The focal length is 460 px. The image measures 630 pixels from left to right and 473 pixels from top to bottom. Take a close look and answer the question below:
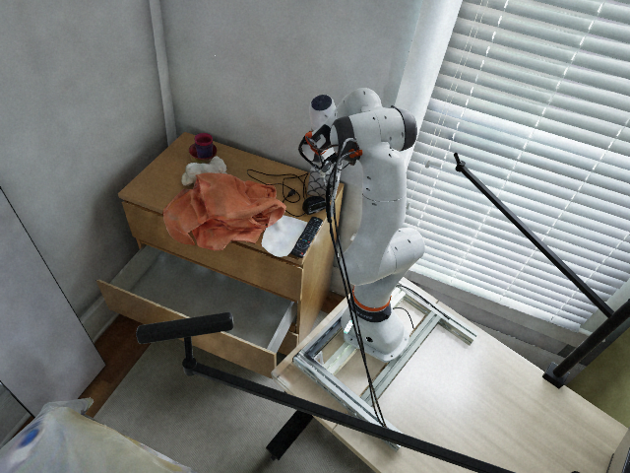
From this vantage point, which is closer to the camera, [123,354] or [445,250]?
[445,250]

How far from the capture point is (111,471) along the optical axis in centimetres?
121.0

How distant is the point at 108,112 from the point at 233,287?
2.924 feet

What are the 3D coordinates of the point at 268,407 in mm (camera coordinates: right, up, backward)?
(-210, -767, -2052)

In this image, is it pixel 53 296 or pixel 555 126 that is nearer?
pixel 555 126

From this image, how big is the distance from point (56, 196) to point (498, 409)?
1658mm

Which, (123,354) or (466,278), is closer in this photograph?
(466,278)

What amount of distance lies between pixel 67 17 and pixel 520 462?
188.2 cm

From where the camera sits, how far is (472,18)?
4.242 feet

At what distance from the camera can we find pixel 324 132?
1.323 metres

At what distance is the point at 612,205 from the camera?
1515 millimetres

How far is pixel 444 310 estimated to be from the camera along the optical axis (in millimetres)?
1573

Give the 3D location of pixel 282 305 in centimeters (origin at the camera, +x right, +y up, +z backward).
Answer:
(-14.9, -31.3, -205.6)

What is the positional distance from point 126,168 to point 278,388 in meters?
1.195

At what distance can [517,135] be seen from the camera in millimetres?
1471

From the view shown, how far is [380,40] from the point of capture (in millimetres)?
1510

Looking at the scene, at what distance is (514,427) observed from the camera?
1.356 metres
